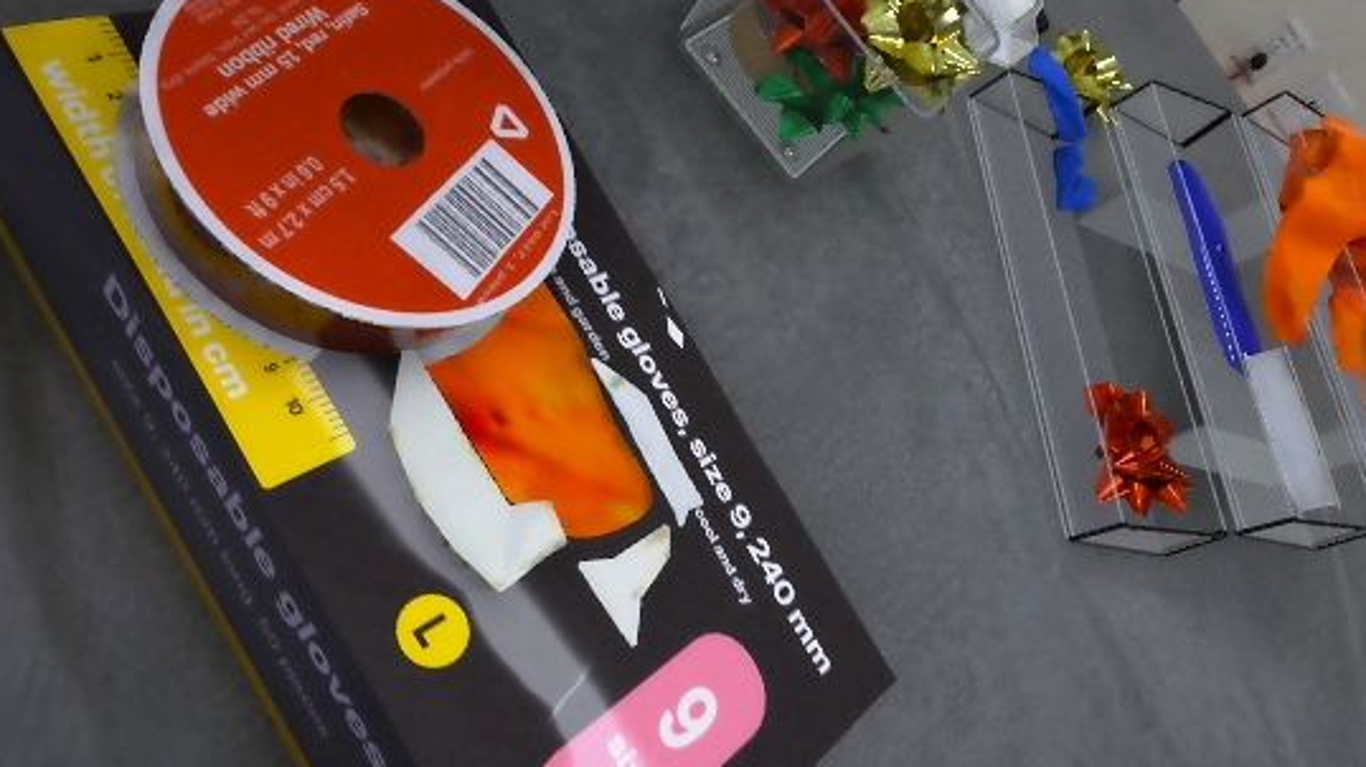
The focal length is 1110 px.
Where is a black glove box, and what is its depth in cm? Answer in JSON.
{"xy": [509, 587], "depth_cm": 25.2}
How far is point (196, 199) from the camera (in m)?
0.219
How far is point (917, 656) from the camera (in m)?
0.407
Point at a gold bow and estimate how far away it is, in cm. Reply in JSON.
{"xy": [933, 52], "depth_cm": 41.9}
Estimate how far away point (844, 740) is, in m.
0.370
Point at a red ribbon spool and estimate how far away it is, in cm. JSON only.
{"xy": [326, 151], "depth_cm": 24.2}
